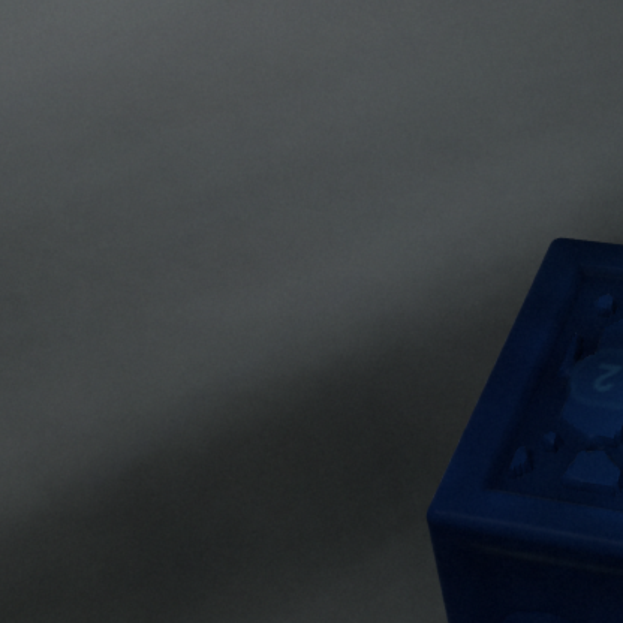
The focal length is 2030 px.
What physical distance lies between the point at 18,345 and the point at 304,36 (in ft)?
0.464

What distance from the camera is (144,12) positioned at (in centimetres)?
63.2

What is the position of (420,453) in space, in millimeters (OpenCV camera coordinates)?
(25, 33, 474)

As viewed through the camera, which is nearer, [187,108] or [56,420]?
[56,420]

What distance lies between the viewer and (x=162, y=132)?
584 millimetres

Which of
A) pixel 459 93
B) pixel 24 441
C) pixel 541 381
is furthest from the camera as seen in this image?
pixel 459 93

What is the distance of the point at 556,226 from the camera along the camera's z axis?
0.524 meters

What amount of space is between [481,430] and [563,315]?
0.077 ft

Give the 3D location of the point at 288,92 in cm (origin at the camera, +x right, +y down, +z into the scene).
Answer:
(-0.7, -6.3, 58.8)

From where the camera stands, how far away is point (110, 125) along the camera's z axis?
59.2cm

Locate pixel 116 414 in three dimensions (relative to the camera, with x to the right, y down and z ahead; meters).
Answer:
(-0.048, 0.025, 0.502)

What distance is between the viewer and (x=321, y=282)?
0.525 meters

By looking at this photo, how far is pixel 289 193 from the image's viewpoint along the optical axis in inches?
21.79

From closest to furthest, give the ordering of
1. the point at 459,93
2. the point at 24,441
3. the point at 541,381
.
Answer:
the point at 541,381 → the point at 24,441 → the point at 459,93

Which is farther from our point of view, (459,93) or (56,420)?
(459,93)

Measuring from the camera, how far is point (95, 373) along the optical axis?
0.514 meters

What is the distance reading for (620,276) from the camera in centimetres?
27.2

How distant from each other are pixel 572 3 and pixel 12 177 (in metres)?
0.171

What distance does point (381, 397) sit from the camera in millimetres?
490

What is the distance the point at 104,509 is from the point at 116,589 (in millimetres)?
25

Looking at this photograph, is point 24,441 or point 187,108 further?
point 187,108

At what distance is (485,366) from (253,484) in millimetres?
64

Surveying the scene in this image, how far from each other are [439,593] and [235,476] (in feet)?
0.206
